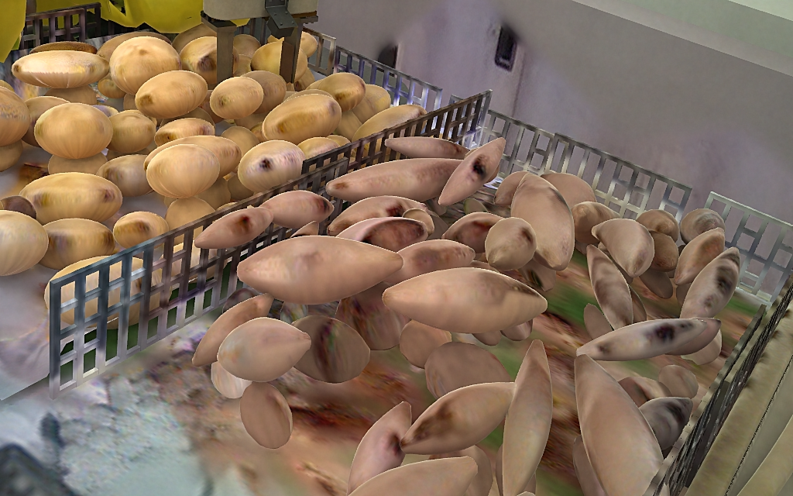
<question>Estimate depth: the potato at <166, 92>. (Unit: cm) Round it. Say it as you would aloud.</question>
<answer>ninety-six centimetres</answer>
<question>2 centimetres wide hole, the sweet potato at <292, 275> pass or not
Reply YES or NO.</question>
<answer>NO</answer>
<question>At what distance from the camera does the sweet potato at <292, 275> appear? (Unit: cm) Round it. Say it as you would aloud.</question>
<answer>sixty-seven centimetres</answer>
